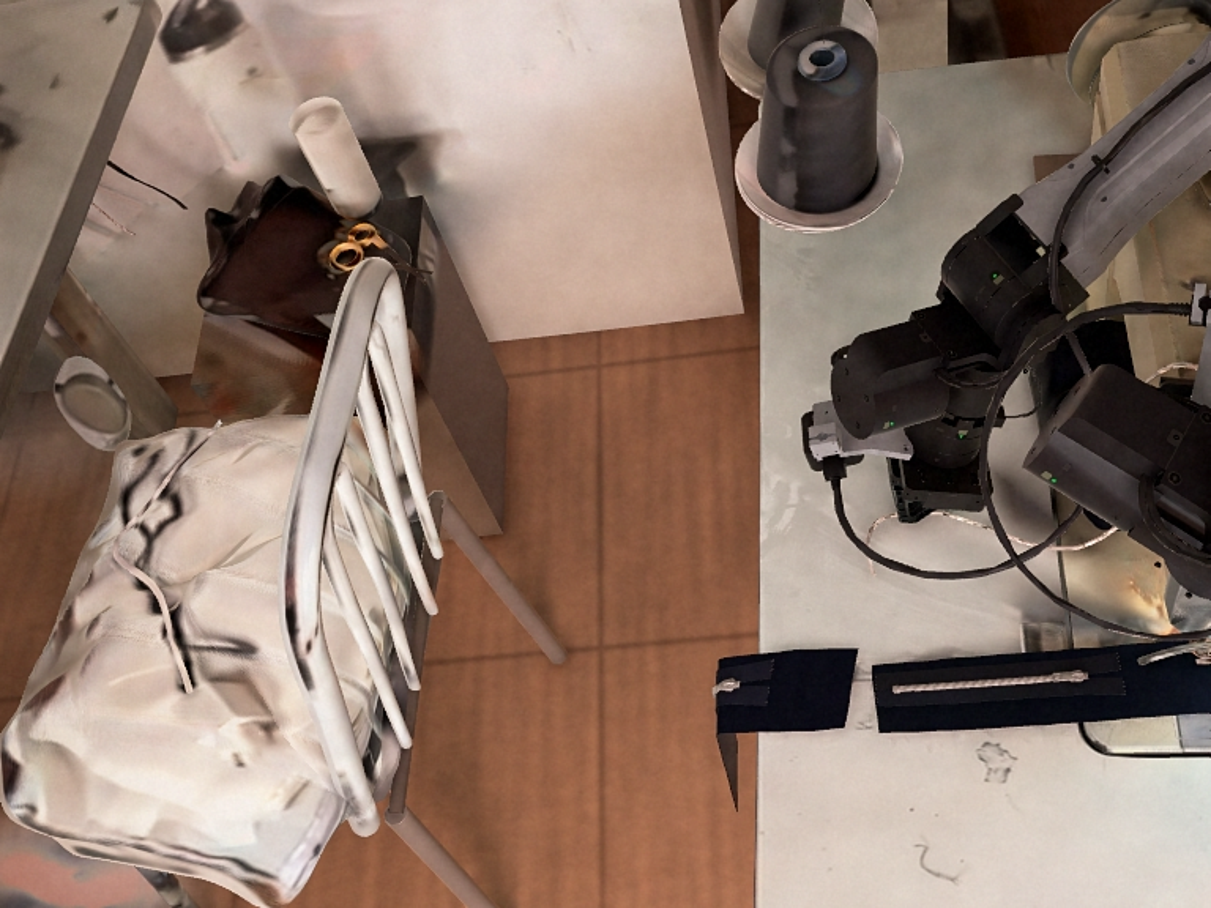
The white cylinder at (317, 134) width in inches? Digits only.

2.6

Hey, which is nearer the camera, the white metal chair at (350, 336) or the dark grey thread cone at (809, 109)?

dark grey thread cone

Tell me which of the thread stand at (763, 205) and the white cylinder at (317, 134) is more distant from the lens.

white cylinder

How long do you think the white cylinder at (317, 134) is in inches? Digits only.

6.8

